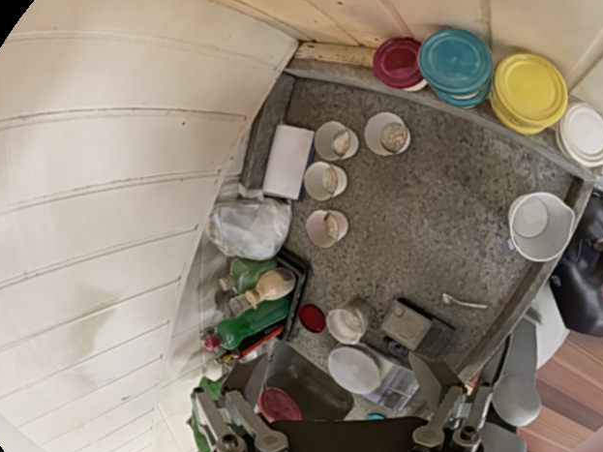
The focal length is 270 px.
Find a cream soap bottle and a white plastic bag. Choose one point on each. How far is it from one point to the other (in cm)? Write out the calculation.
Cream soap bottle: pixel (274, 279), depth ≈ 58.6 cm
White plastic bag: pixel (263, 239), depth ≈ 57.9 cm
Gap across the image ≈ 9.2 cm
Depth gap = 58.6 - 57.9 = 0.7 cm
Distance = √(gap across the image² + depth gap²) = √(9.2² + 0.7²) = 9.2 cm
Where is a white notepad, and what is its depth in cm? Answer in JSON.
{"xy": [279, 175], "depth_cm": 56.6}
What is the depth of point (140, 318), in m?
0.41
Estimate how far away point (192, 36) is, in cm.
25.5
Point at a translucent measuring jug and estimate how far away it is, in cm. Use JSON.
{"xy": [535, 226], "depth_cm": 34.4}
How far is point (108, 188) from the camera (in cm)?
27.6
